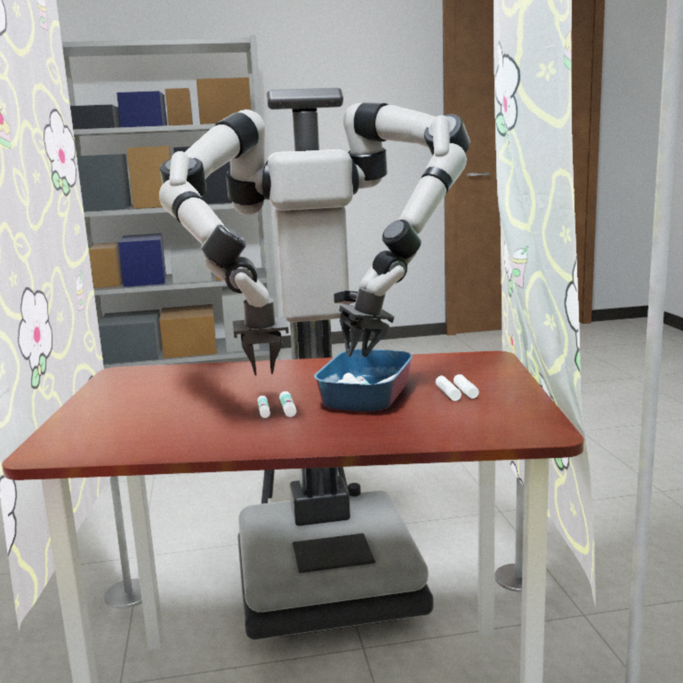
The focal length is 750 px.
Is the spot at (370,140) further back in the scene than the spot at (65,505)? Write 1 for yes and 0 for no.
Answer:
1
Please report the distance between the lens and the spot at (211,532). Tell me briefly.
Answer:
The depth is 2.53 m.
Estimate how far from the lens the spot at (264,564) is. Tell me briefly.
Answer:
I'd say 1.95 m.
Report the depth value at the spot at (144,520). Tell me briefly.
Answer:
I'd estimate 1.85 m.
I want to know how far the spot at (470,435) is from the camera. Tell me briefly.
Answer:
Around 1.32 m.
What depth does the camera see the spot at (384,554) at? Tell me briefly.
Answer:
The camera is 1.97 m from the spot at (384,554).
